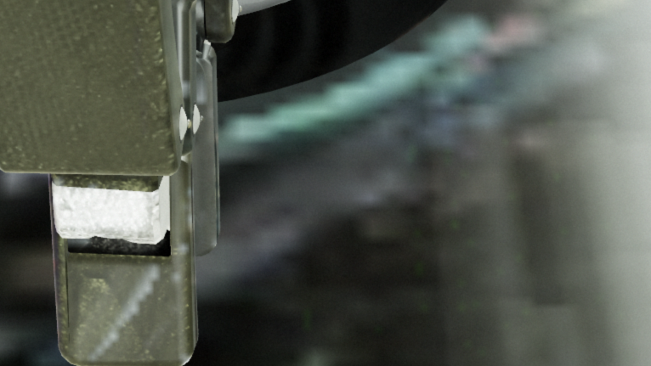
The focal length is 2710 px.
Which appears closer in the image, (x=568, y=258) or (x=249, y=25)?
(x=568, y=258)

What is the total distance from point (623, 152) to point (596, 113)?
1.8 centimetres

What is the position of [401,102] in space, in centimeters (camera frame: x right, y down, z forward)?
(2.0, -2.2, 72.9)

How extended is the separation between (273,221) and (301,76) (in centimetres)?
10.6

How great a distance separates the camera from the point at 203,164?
47.2 cm

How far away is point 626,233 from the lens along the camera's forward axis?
68.8 cm

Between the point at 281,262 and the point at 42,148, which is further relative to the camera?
the point at 281,262

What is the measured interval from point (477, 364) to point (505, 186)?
69mm

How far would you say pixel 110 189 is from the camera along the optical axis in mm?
417

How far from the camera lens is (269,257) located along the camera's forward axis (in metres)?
0.678

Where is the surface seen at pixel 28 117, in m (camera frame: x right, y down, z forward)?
(-0.043, -0.009, 0.394)

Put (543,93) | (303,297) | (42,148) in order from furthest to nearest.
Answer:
(543,93) > (303,297) > (42,148)

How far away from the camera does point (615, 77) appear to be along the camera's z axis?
0.740 meters

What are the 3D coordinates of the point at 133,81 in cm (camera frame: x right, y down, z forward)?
(-2.7, -1.4, 38.7)

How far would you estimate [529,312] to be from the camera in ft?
2.177

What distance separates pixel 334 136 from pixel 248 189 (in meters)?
0.032

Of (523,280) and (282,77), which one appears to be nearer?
(523,280)

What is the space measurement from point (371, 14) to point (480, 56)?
7.3 cm

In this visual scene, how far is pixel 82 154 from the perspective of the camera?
15.69 inches

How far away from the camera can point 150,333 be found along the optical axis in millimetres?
440

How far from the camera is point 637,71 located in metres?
0.742

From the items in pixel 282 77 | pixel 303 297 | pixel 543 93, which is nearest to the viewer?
pixel 303 297

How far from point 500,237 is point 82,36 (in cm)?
31.7
